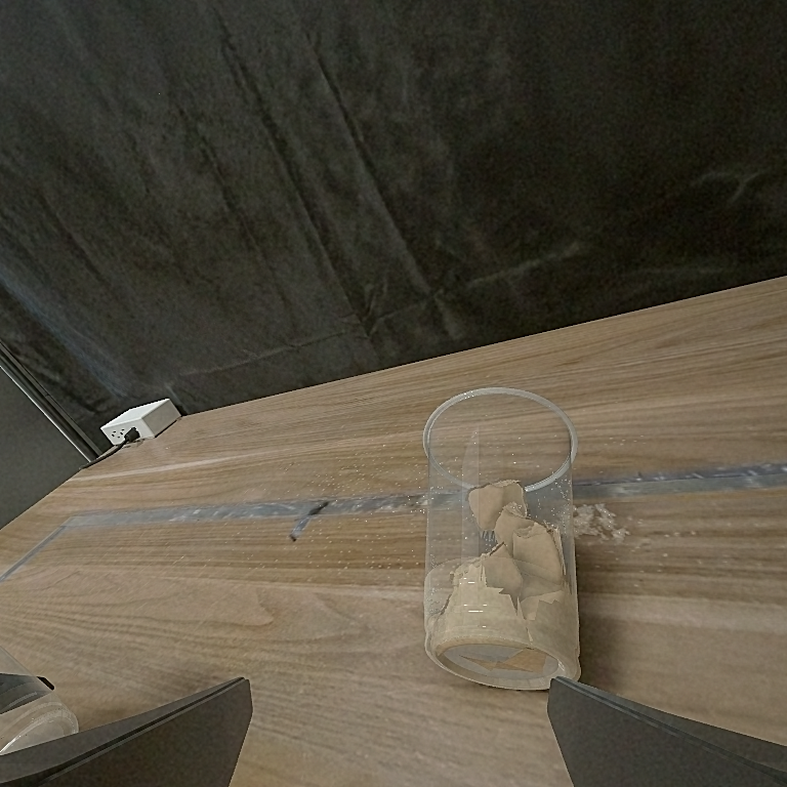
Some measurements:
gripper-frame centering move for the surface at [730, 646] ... Right 136 millimeters and down 43 millimeters
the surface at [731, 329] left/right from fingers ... Right 284 millimeters
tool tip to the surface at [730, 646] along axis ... 53 millimeters
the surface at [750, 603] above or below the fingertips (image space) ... Above
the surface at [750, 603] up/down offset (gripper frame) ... Down 33 millimeters
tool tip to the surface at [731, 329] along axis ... 266 millimeters
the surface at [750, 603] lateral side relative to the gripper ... Right
